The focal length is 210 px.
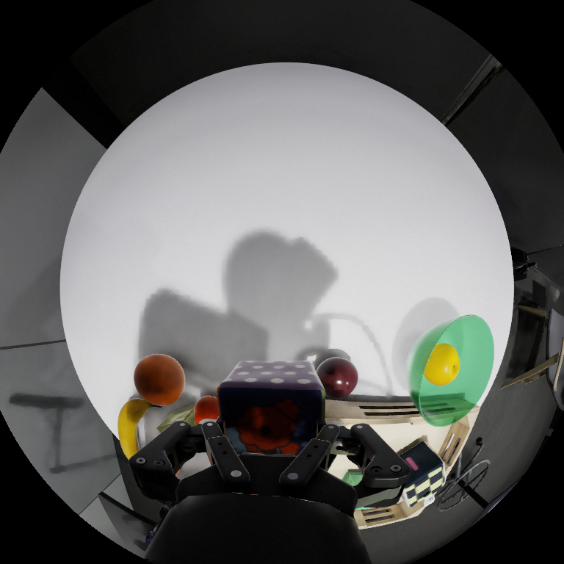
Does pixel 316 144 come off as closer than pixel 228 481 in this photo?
No

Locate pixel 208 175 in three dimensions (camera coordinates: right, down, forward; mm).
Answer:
(-116, -167, 294)

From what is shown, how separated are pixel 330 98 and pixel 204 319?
18.71 inches

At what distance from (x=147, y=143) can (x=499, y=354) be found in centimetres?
84.7

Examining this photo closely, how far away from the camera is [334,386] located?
0.713 feet

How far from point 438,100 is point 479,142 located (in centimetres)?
23.5

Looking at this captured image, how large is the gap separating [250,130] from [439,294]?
0.417 meters

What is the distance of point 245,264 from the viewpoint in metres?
0.280

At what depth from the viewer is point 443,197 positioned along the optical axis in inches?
11.55

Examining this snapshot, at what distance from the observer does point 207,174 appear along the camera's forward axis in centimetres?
29.4

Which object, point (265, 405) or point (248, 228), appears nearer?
point (265, 405)

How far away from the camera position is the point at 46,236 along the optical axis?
48.4 cm

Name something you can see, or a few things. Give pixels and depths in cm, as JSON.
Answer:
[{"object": "green bowl", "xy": [463, 394], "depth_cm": 20.6}, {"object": "banana", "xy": [131, 420], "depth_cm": 22.4}, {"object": "dark purple plum", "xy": [330, 374], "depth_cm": 22.2}, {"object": "orange fruit", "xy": [161, 374], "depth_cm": 20.8}]

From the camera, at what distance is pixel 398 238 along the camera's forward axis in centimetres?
28.4

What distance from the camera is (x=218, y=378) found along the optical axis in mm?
264

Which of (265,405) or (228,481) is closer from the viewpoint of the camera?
(228,481)

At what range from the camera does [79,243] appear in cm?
28.4

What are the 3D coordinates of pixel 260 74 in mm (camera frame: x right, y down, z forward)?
(-50, -478, 324)
